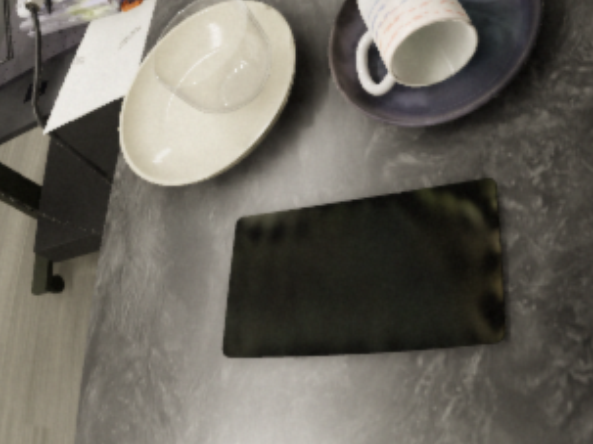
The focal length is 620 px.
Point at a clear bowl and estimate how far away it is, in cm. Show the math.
Pixel: (224, 75)
Endpoints: (177, 95), (255, 17)
Size in the image = √((255 - 177)² + (95 - 17)²) = 110 px
Physical size ≈ 10.4 cm
Distance from the camera = focal length · physical size / size in the image = 620 · 10.4 / 110 = 58.6 cm
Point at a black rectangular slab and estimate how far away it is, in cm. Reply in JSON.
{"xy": [421, 241], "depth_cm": 48.8}
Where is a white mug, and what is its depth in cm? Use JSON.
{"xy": [439, 30], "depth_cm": 56.8}
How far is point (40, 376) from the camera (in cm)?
168.4
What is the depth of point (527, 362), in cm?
41.3
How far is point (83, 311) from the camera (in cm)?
173.1
